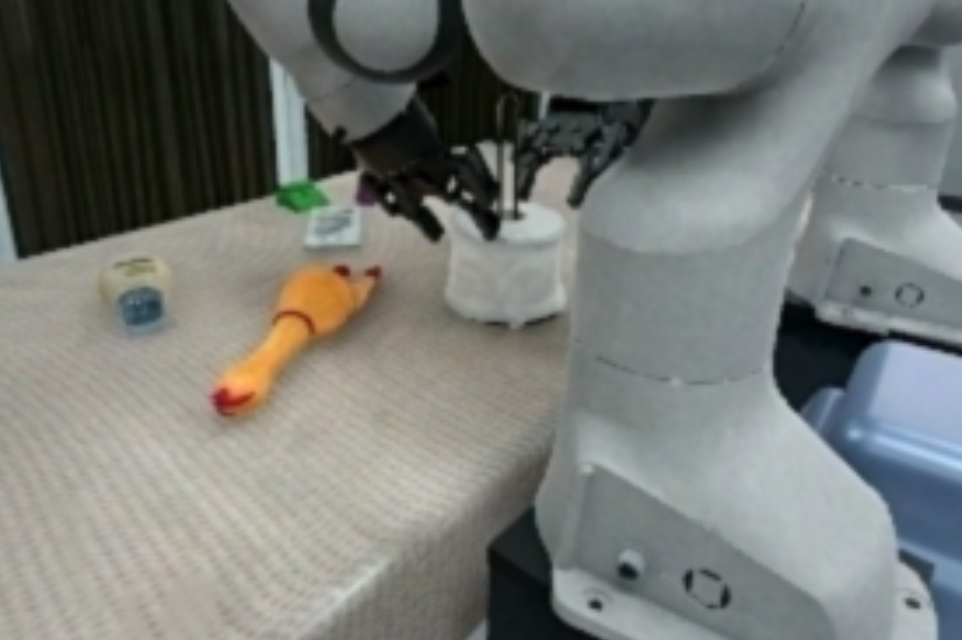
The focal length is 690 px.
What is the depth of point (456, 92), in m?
1.923
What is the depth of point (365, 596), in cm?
41.8
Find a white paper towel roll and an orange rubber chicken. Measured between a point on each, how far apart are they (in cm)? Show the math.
White paper towel roll: pixel (533, 264), depth: about 71.2 cm
Orange rubber chicken: pixel (299, 306), depth: about 68.0 cm
Offset across the image: about 24.0 cm
Depth offset = 71.2 - 68.0 = 3.2 cm
Straight-line distance = sqrt(offset across the image^2 + depth offset^2) = sqrt(24.0^2 + 3.2^2) = 24.2 cm
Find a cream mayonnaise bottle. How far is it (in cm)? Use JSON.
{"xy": [124, 292], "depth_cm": 72.1}
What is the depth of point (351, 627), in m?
0.414
